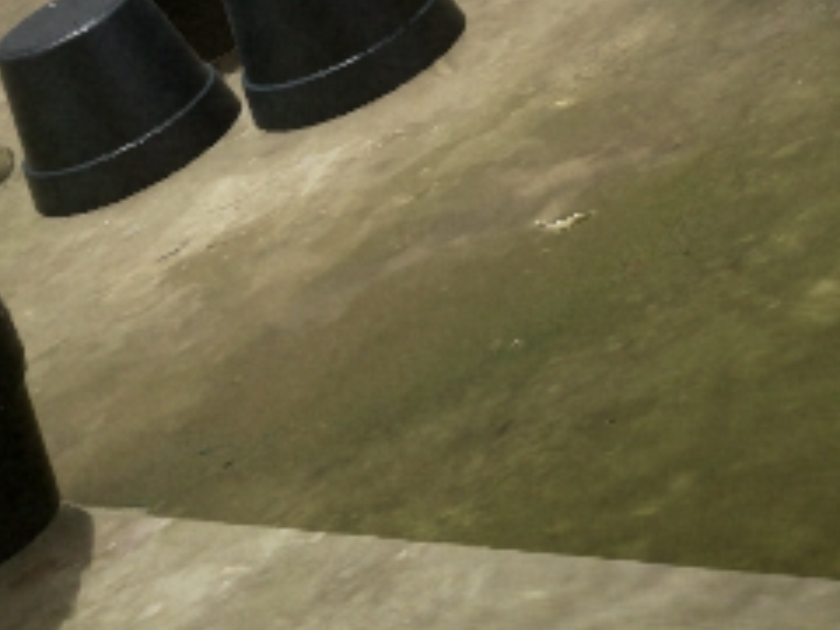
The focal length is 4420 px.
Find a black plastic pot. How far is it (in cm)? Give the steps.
Pixel: (92, 113)
Opposite edges: (17, 135), (192, 48)
Size in the image = √((192 - 17)² + (135 - 48)²) = 195 px
Real size ≈ 18.5 cm
Depth = focal length × real size / size in the image = 4420 × 18.5 / 195 = 419.3 cm
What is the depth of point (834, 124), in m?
3.45
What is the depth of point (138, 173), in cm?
413.2
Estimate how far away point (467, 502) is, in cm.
313.9
